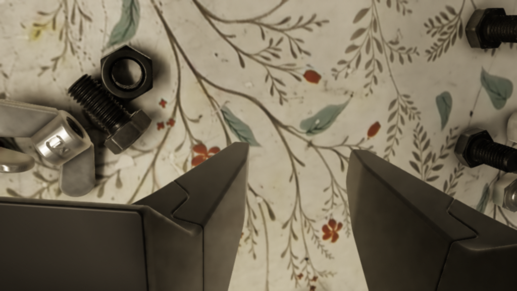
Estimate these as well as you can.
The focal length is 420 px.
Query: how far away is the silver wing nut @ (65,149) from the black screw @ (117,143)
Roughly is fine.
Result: 2 centimeters
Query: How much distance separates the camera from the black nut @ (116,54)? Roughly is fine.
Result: 17 centimeters
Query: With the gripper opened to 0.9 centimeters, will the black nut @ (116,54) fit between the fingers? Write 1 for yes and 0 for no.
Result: 0
